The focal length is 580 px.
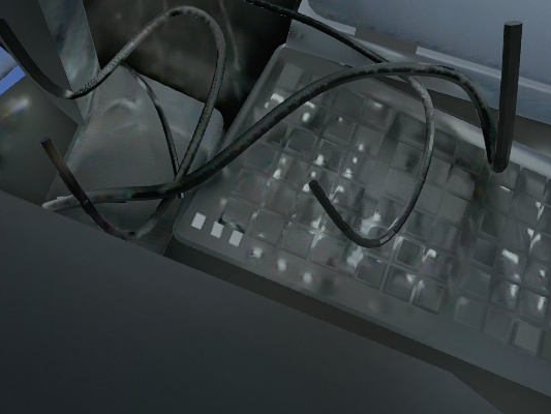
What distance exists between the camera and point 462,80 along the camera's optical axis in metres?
0.337

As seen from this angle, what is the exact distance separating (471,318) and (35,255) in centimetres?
25.3

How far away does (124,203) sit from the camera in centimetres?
35.5

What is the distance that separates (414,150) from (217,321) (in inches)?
8.41

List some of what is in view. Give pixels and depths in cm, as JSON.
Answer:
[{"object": "black cable", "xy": [390, 232], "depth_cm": 32.5}]

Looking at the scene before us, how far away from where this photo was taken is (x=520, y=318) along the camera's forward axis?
0.347 metres

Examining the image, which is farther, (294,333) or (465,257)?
(465,257)

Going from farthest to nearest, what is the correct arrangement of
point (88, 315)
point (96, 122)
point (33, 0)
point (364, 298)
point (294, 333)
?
point (96, 122) → point (364, 298) → point (33, 0) → point (294, 333) → point (88, 315)

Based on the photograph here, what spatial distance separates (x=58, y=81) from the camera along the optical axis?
1.007ft

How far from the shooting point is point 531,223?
360mm

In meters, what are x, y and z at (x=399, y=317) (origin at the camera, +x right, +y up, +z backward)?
(0.072, -0.064, -0.335)

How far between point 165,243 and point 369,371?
184 mm

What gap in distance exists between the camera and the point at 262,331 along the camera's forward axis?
0.655ft

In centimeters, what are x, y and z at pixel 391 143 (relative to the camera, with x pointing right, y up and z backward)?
(7.2, 4.0, -36.2)

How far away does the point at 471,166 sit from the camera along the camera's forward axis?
1.191 feet

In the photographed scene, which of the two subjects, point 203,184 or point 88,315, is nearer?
point 88,315

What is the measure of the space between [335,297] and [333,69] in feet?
0.473

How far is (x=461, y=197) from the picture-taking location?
1.185 feet
